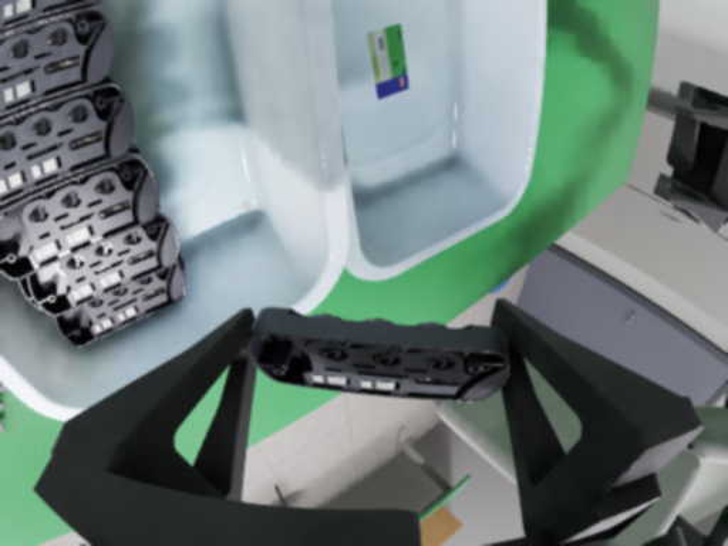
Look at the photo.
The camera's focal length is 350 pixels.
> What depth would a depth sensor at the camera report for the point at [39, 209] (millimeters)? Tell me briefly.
It's roughly 99mm from the lens.
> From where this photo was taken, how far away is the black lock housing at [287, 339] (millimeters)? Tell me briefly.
It's about 121mm away.
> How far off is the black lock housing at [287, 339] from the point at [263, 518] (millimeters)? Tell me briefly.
Approximately 83mm.
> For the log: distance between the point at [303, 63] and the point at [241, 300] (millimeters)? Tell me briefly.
I get 135mm.
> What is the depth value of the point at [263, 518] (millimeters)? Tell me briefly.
Maybe 39mm.
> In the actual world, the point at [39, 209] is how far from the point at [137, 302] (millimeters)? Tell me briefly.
Approximately 86mm.
